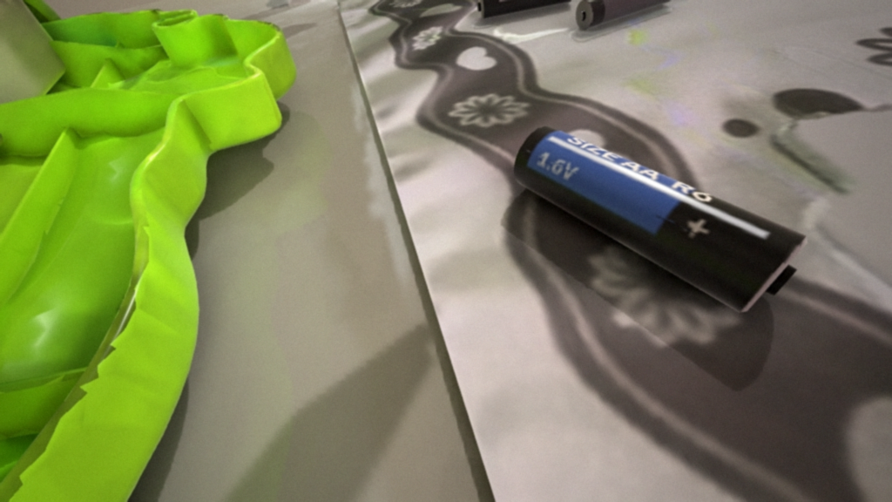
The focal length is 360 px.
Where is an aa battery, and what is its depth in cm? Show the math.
Position in the image: (608, 184)
Edge pixels: (639, 253), (671, 177)
Apparent size = sqrt((671 - 639)^2 + (253 - 177)^2) = 82 px
Actual size ≈ 1.4 cm
Distance from the camera = focal length * actual size / apparent size = 360 * 1.4 / 82 = 6.1 cm
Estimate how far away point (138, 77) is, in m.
0.148
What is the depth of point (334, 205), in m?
0.097
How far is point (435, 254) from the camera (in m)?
0.076
